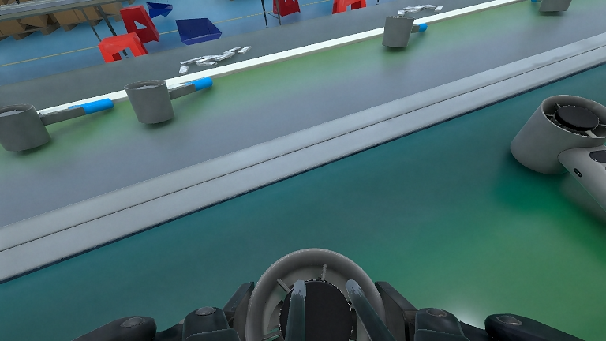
Q1. What's the z-distance of the surface at <158, 68> from the camera?
A1. 61.7 centimeters.

Q2. the surface at <181, 106> further from lens than the surface at <525, 309>
Write 1 for yes and 0 for no.
A2. 1

Q3. What's the spatial distance between the surface at <108, 275> and the surface at <312, 77>?
A3. 42.6 centimeters.

